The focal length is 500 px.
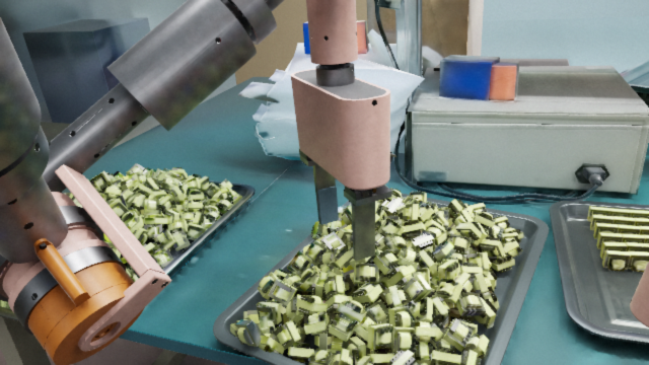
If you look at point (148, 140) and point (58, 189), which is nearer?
point (58, 189)

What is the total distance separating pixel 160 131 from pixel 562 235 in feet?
3.178

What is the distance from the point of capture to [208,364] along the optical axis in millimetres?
1508

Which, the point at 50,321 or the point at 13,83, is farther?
the point at 50,321

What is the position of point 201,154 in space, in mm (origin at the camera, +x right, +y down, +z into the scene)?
(-268, -61, 1086)

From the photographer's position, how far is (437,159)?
0.827 metres

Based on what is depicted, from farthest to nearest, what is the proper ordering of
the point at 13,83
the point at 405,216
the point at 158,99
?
the point at 405,216, the point at 158,99, the point at 13,83

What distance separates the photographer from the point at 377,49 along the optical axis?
3.138 ft

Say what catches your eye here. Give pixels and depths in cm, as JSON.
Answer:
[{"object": "loose component", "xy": [386, 259], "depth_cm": 52.7}, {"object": "metal equipment box", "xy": [586, 145], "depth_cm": 74.9}, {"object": "metal tray", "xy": [175, 254], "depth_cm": 71.7}]

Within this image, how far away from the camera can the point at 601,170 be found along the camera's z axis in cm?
73.9

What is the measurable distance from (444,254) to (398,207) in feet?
0.327

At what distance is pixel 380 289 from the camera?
0.513 meters

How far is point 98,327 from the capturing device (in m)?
0.299

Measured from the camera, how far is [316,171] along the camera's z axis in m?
0.546

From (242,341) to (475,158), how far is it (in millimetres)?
489

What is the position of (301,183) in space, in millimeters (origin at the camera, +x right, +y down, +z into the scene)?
(-42, 1, 911)

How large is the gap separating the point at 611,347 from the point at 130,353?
1.455 meters

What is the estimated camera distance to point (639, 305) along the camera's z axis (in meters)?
0.377
